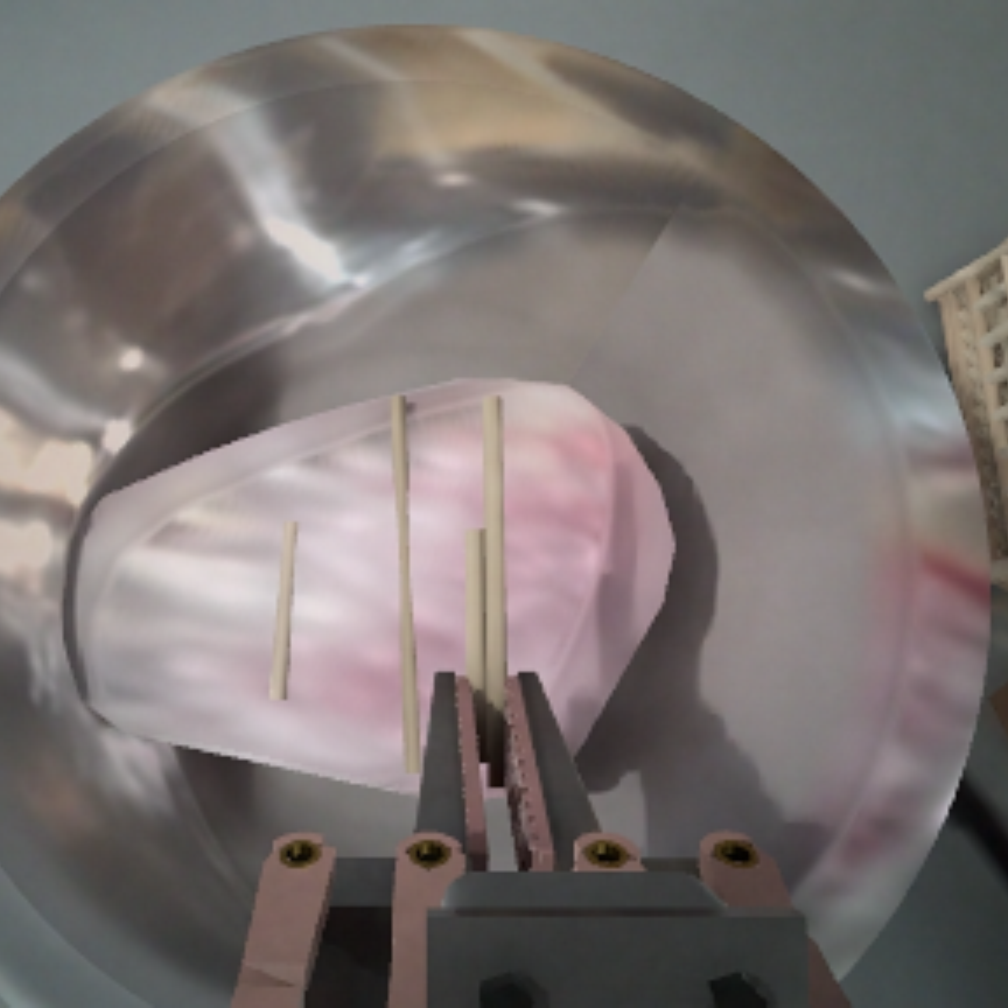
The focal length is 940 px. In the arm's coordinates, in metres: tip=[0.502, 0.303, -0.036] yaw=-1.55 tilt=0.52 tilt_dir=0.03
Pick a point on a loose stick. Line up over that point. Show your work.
Loose stick: at (491, 456)
Spot straight below the gripper: (472, 717)
Offset right in the picture ≈ 0.001 m
Offset up in the picture ≈ 0.056 m
Picture right, in the arm's axes = (cos(yaw), sin(yaw)) = (cos(-1.55), sin(-1.55)) = (0.021, -1.000)
Picture up, in the arm's axes = (-sin(yaw), cos(yaw)) = (1.000, 0.021)
Move = offset right × picture right + offset up × picture up = 0.001 × (0.021, -1.000) + 0.056 × (1.000, 0.021) = (0.056, 0.000) m
New position = tip + move = (0.502, 0.303) + (0.056, 0.000) = (0.558, 0.303) m
Length of the move = √(0.056² + 0.000²) = 0.056 m
Lined up to begin with (within 0.02 m)? 0.056 ≥ 0.02, so no
